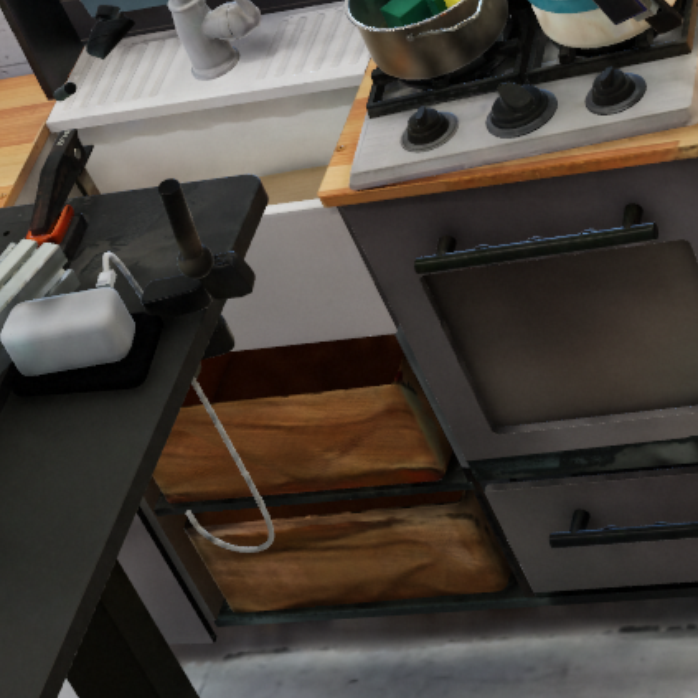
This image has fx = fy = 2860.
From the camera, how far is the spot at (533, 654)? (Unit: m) about 2.7 m
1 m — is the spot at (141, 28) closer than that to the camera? no
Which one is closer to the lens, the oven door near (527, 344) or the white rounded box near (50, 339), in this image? the white rounded box
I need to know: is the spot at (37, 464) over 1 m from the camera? yes
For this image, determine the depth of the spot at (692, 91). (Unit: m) about 2.2 m
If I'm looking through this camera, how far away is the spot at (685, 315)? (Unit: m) about 2.4 m
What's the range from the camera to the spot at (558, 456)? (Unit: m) about 2.5 m
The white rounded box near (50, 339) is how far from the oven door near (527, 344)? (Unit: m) about 0.6 m
